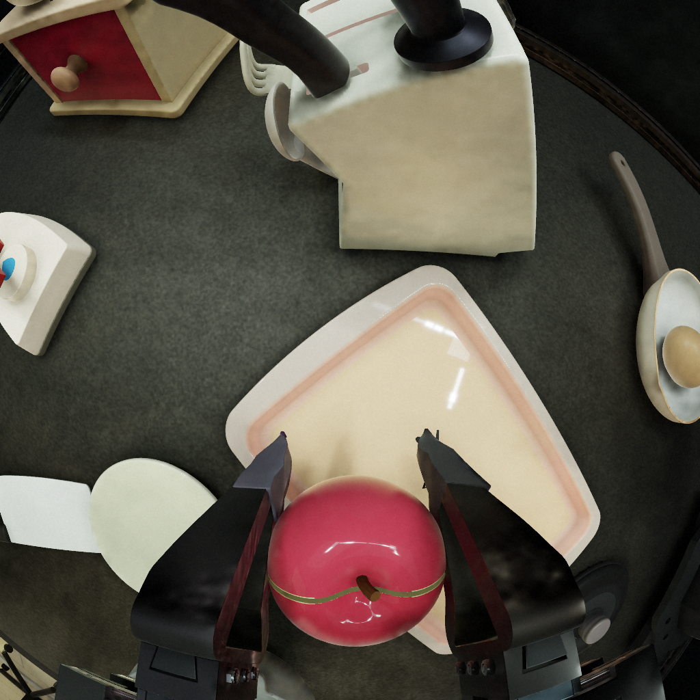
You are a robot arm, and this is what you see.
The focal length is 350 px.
[request] Please report the distance between the lens and the toy sharpening steel near (441, 30). Answer in inches. Round it.
[reply] 2 in
[request] Please report the distance between the lens and point (492, 453). Answer in inches. Round it.
[reply] 7 in
[request] Please report the distance between the lens and point (357, 387). Answer in inches. Round it.
[reply] 7 in
